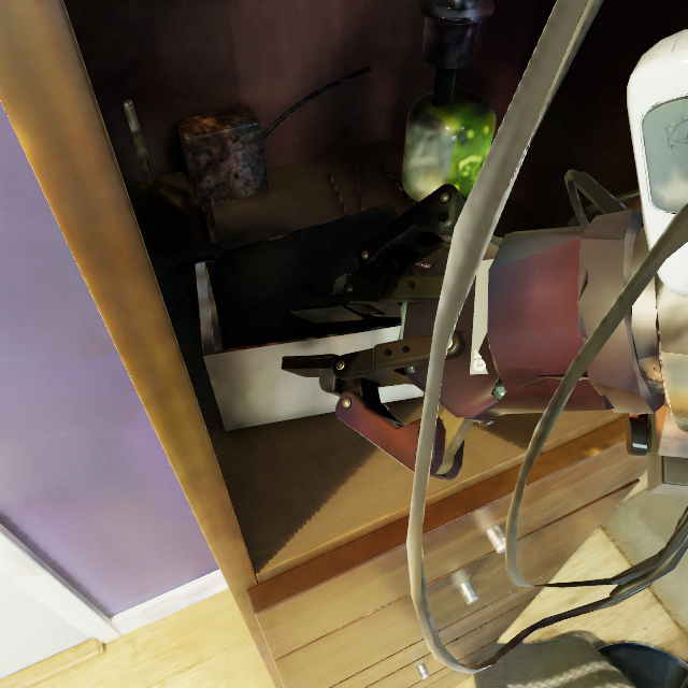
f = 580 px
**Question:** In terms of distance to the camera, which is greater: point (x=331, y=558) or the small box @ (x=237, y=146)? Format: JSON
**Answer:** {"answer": "small box @ (x=237, y=146)"}

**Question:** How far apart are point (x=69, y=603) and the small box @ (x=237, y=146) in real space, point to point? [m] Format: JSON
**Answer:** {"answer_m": 0.996}

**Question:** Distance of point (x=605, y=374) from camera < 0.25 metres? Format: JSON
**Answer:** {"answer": true}

